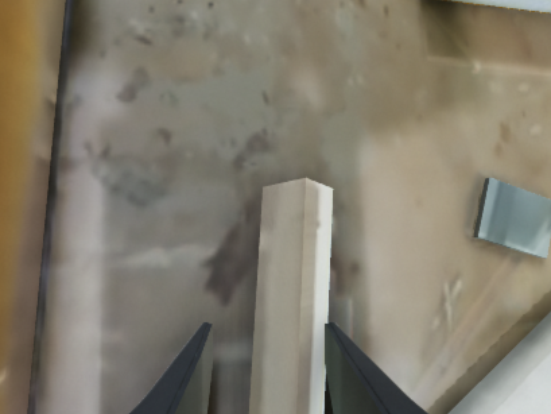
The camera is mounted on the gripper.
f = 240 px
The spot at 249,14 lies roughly 11 cm from the fingertips.
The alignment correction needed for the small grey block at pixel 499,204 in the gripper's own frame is 8 cm right and 4 cm up.
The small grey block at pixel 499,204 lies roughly 10 cm from the fingertips.
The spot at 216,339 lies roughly 2 cm from the fingertips.
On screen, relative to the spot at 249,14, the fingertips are lower.
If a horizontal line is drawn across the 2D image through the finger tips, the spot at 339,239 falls above it.
